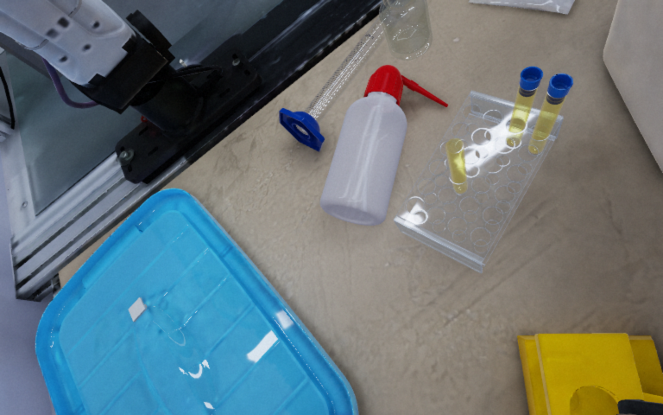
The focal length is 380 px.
Tell me the distance between the camera and the clear plastic rack located at (439, 188). Answer in centimeters. Answer: About 29.9 cm.
Tell me the distance between the camera and the small clear glass beaker located at (397, 29). Answer in centimeters. Answer: About 35.7 cm.
Tell me the distance between the camera and the clear graduated cylinder located at (308, 130). Answer in centimeters. Answer: About 37.0 cm.
Tell me the distance between the camera and the test tube located at (520, 118). Answer in centimeters. Answer: About 28.0 cm.
Tell me the distance between the camera and the white wash bottle located at (367, 168). Answer in centimeters. Answer: About 30.4 cm.
Tell me the distance between the camera and the point at (346, 32). Answer in centimeters. Answer: About 43.7 cm.
